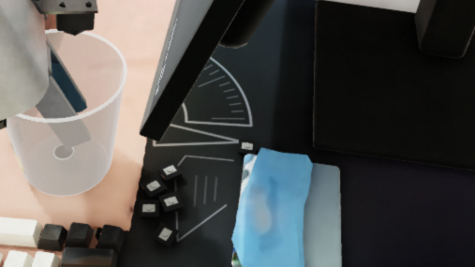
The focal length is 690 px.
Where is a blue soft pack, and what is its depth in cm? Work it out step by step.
Position in the image: (253, 234)
Endpoints: (239, 206), (303, 211)
Size in pixels = √((303 − 239)² + (211 − 206)²) = 64 px
True size ≈ 4.7 cm
Distance from the camera = focal length × true size ÷ size in pixels = 690 × 4.7 ÷ 64 = 50.7 cm
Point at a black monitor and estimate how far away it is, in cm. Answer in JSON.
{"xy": [385, 66], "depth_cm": 65.7}
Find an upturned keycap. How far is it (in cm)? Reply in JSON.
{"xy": [161, 235], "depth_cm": 49.3}
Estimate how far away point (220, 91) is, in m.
0.622
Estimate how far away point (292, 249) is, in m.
0.481
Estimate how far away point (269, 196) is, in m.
0.509
